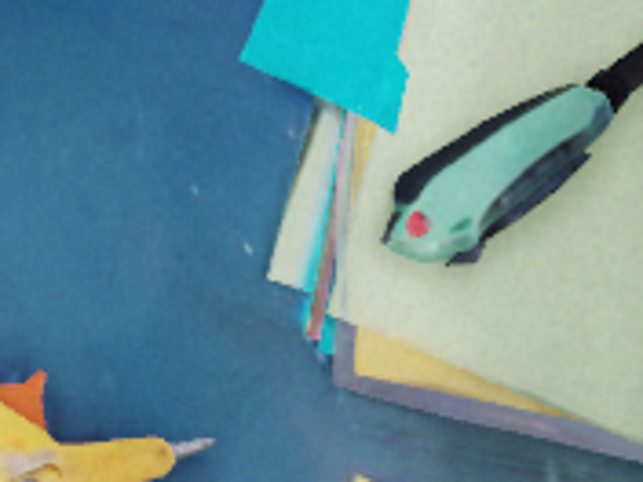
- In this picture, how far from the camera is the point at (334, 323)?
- 2.87 m.
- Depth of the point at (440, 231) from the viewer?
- 2.89 m.
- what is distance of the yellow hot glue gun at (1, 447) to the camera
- 2.76 m.
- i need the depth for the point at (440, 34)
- 2.97 m.
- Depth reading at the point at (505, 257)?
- 2.92 m.
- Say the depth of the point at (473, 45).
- 2.97 m.
